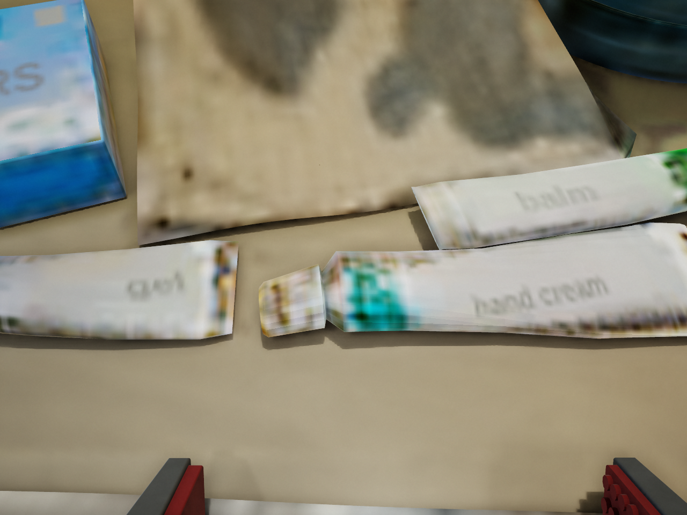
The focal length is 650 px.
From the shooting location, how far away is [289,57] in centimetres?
20.4

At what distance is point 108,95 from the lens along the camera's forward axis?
0.726ft

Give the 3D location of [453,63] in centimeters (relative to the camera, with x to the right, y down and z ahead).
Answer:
(3.7, -6.4, 21.4)

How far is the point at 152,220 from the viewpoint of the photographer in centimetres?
19.3

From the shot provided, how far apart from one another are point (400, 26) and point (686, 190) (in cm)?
10.3

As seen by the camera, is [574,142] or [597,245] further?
[574,142]

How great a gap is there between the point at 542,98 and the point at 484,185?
1.65 inches

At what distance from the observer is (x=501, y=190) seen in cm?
19.0

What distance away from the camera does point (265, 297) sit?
0.17 metres

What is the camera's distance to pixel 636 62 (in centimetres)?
22.9

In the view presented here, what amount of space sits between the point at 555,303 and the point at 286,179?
0.281ft

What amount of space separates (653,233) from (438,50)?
89 millimetres

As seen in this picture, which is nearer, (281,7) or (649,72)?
(281,7)

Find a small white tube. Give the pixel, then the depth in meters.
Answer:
(139, 288), 0.176 meters

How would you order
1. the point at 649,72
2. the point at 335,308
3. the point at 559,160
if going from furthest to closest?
the point at 649,72, the point at 559,160, the point at 335,308

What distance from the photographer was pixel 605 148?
0.689 ft

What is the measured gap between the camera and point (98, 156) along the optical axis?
188 mm

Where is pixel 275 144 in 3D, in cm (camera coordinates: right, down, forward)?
(-2.1, -3.5, 19.8)
